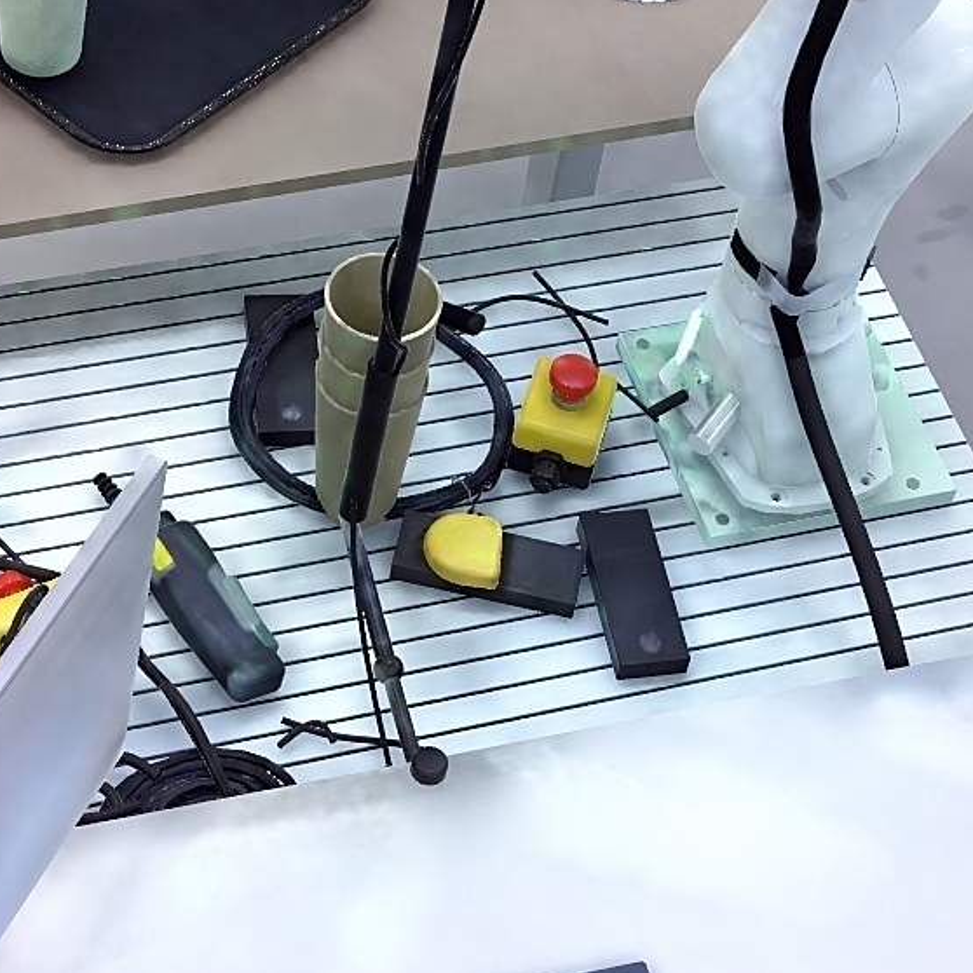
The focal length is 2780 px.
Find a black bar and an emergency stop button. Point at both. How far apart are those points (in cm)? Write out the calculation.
Black bar: at (632, 562), depth ≈ 225.0 cm
Emergency stop button: at (551, 400), depth ≈ 229.0 cm
Gap across the image ≈ 14.7 cm
Depth gap = 229.0 − 225.0 = 4.0 cm
Distance = √(gap across the image² + depth gap²) = √(14.7² + 4.0²) = 15.2 cm
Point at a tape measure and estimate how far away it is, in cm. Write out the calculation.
Pixel: (461, 541)
Edges: (423, 546), (502, 546)
Size in pixels = 502 − 423 = 79 px
True size ≈ 6.3 cm
Distance = focal length × true size / size in pixels = 2780 × 6.3 / 79 = 221.7 cm
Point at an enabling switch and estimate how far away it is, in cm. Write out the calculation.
Pixel: (229, 633)
Edges: (177, 631), (240, 585)
Size in pixels = √((240 − 177)² + (631 − 585)²) = 78 px
True size ≈ 6.0 cm
Distance = focal length × true size / size in pixels = 2780 × 6.0 / 78 = 213.8 cm
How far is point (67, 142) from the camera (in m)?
2.281
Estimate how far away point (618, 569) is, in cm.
224.4
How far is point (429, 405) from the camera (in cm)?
235.5
